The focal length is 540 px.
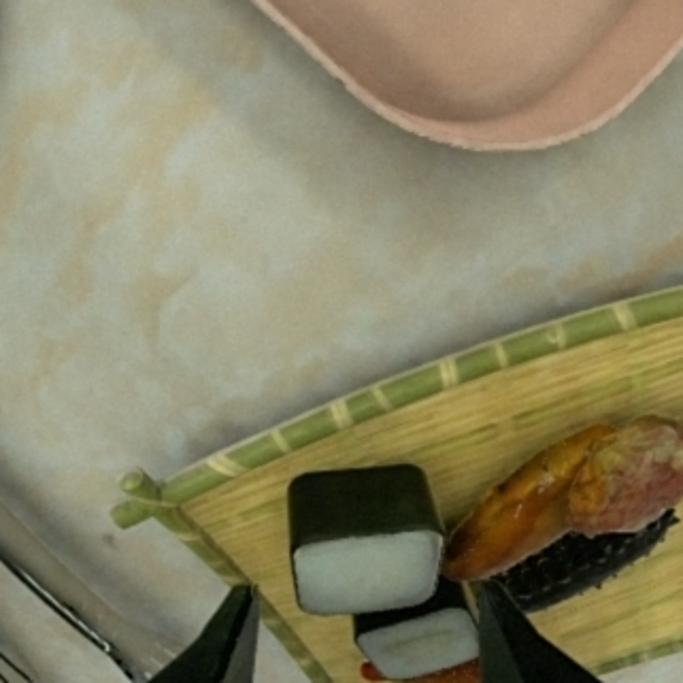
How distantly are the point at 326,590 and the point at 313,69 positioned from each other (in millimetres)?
139

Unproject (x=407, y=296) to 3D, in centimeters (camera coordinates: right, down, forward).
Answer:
(1.8, -1.2, 14.5)

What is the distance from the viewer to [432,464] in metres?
0.160

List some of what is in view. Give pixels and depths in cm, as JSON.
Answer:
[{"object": "meat", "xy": [630, 490], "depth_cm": 12.5}]

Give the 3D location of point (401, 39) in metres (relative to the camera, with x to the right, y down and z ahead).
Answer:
(0.014, -0.071, 0.113)

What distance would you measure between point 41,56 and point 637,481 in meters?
0.193

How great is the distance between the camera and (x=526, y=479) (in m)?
0.147

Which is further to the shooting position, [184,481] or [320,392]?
[320,392]

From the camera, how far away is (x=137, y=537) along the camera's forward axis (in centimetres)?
19.0

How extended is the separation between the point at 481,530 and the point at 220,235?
113 millimetres

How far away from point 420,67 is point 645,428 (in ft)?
0.361

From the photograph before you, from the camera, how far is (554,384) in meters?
0.146

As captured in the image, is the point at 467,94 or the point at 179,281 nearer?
the point at 467,94

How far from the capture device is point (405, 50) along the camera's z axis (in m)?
0.114

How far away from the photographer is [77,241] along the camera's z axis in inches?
5.47

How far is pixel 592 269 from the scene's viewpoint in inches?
5.58

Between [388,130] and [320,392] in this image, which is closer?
[388,130]

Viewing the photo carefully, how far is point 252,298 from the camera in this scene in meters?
0.146
